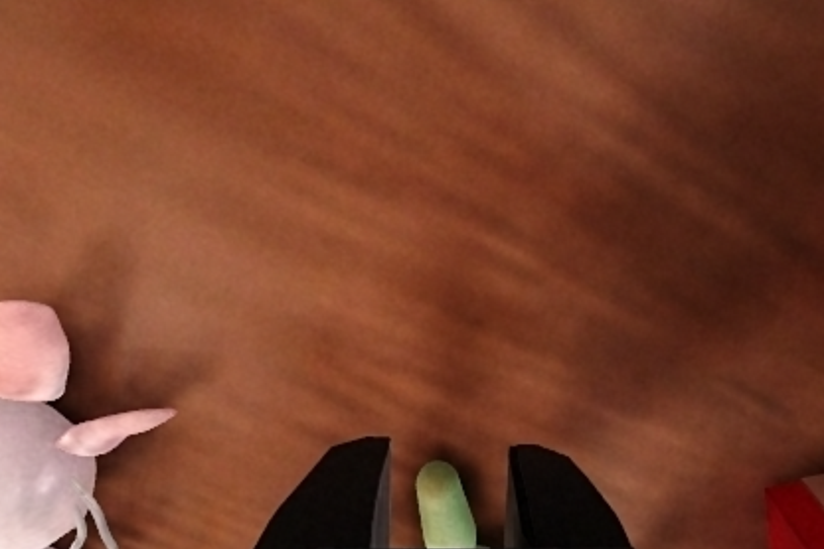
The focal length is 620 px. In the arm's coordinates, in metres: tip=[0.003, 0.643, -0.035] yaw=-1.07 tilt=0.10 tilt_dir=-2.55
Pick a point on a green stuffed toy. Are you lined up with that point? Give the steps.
Green stuffed toy: at (439, 514)
Going straight down, the gripper lands at: (448, 428)
Offset right in the picture ≈ -0.002 m
Offset up in the picture ≈ -0.016 m
Picture right, in the arm's axes = (cos(yaw), sin(yaw)) = (cos(-1.07), sin(-1.07)) = (0.480, -0.877)
Picture up, in the arm's axes = (-sin(yaw), cos(yaw)) = (0.877, 0.480)
Move = offset right * picture right + offset up * picture up = -0.002 * (0.480, -0.877) + (-0.016) * (0.877, 0.480) = (-0.015, -0.006) m
Target = tip + move = (0.003, 0.643) + (-0.015, -0.006) = (-0.012, 0.637) m
Length of the move = sqrt((-0.015)^2 + (-0.006)^2) = 0.016 m
Lined up (within 0.02 m)? 0.016 < 0.02, so yes
